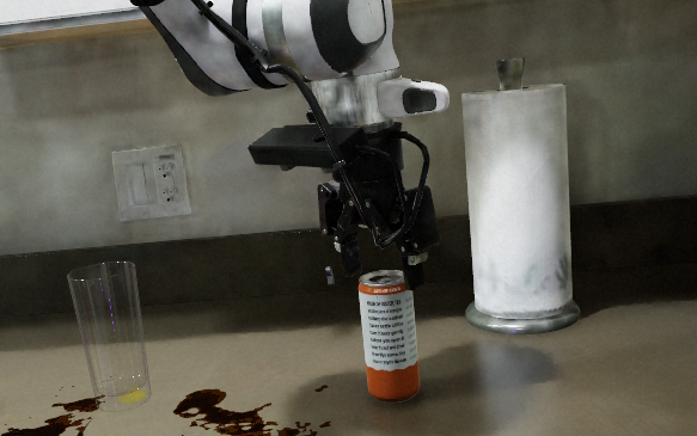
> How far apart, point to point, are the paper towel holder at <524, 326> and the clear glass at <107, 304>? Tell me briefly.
approx 50.9 centimeters
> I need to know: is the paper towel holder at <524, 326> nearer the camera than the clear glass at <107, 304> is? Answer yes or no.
no
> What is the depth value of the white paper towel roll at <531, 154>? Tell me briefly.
Approximately 95.0 centimeters.
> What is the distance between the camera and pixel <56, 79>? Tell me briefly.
Its depth is about 122.0 centimeters.
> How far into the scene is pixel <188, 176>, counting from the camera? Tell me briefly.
About 124.5 centimeters.
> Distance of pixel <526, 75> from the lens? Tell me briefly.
I'd say 119.4 centimeters.
